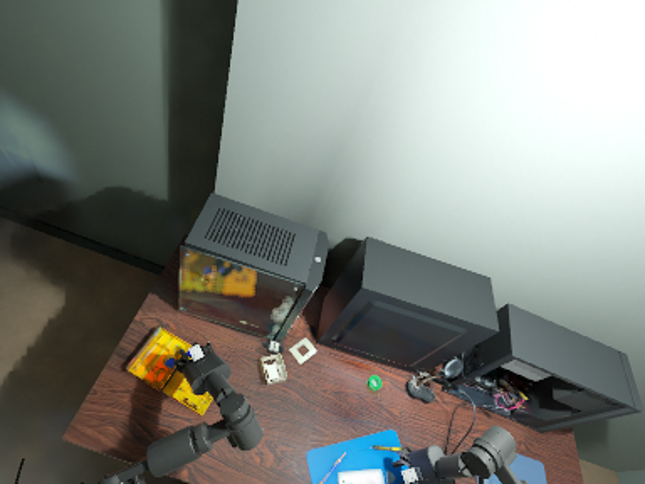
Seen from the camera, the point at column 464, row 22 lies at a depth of 69.2 cm.
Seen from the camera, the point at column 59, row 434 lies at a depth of 145.8 cm.
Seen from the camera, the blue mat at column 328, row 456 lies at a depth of 107.1 cm.
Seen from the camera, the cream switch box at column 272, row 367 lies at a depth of 116.5 cm.
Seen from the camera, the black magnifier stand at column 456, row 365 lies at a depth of 110.7 cm.
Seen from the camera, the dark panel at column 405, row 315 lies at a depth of 101.7 cm.
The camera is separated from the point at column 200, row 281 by 99.8 cm.
